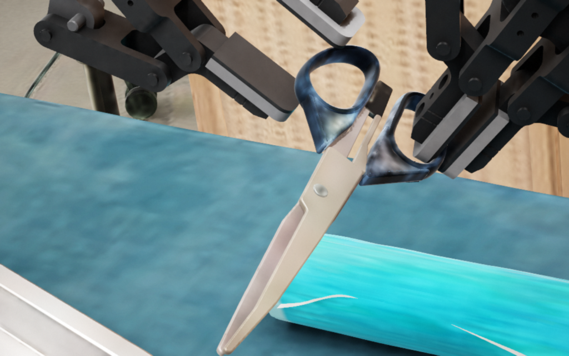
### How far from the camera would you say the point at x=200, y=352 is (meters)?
0.834

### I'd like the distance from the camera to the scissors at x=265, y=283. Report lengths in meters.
0.550

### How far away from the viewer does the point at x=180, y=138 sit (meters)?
1.046

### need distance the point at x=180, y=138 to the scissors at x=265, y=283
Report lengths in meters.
0.503

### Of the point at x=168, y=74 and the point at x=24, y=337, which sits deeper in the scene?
point at x=24, y=337

